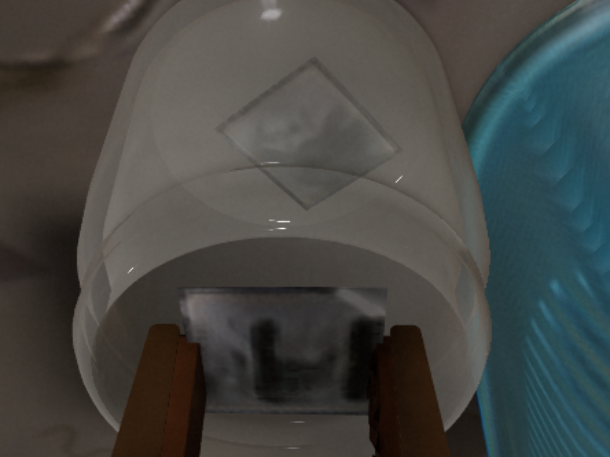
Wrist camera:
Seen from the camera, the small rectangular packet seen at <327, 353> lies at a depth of 11.3 cm.
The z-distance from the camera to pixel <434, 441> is 10.2 cm.
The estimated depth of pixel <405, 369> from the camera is 11.0 cm.
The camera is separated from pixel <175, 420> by 10.5 cm.
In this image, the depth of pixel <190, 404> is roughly 10.7 cm.
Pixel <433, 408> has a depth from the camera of 10.5 cm.
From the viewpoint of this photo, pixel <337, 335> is 11.1 cm away.
